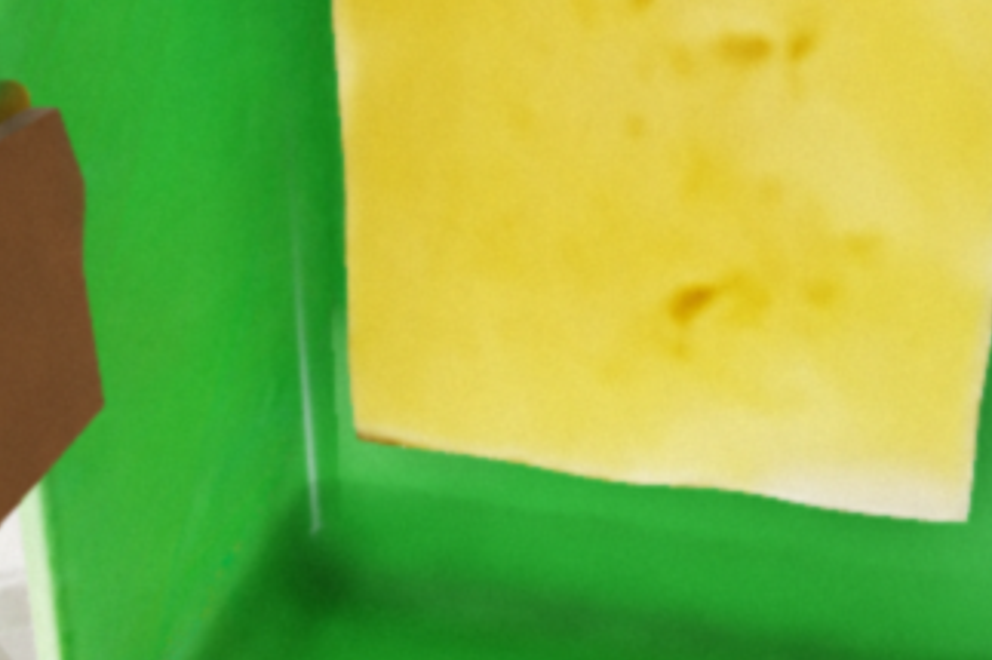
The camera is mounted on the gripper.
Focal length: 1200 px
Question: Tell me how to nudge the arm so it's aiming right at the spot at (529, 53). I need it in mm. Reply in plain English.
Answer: You'd go 15 millimeters left and 3 millimeters up.

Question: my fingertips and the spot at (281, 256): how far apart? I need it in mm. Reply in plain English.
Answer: Something like 102 millimeters.

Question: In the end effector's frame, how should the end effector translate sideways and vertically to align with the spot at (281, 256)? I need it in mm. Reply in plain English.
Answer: Shift 55 millimeters left and 33 millimeters down.

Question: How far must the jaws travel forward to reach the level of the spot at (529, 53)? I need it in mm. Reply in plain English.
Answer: Roughly 55 millimeters.

